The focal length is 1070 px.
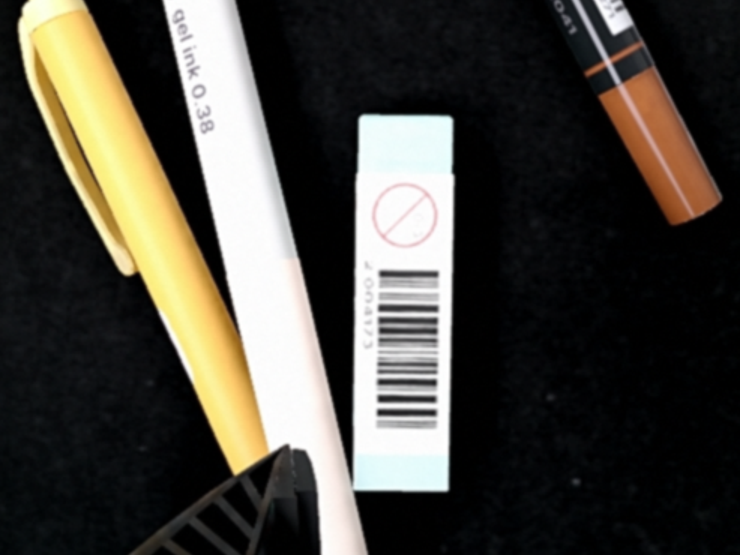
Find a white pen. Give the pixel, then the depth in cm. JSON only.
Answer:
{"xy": [225, 143], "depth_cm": 16.5}

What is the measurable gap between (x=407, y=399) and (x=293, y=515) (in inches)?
2.50

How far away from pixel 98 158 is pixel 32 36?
22 millimetres

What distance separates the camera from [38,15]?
0.553 ft

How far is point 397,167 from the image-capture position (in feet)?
0.545

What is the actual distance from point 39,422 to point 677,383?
10.9 centimetres

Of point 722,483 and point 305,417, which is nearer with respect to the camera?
point 305,417

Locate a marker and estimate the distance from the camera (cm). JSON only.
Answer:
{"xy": [592, 26], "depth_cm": 17.0}

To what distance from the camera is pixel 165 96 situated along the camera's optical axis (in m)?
0.180

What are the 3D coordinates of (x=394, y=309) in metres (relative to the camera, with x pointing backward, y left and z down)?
(-0.167, -0.004, 0.005)

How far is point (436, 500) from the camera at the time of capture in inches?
7.25

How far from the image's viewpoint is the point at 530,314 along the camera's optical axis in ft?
0.599

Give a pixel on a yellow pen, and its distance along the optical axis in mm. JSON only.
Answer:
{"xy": [155, 246], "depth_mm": 170}

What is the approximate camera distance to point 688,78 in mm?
181

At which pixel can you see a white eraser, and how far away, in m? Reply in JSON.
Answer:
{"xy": [422, 267], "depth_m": 0.167}

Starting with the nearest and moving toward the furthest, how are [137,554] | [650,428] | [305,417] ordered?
[137,554]
[305,417]
[650,428]

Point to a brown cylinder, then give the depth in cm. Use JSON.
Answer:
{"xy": [659, 153], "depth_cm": 17.2}

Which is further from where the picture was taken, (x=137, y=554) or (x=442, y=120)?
(x=442, y=120)

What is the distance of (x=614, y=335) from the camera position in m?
0.183

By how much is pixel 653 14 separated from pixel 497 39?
0.027 meters

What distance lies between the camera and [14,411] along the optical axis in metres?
0.182

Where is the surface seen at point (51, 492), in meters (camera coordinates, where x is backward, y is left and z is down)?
(-0.183, 0.054, 0.037)
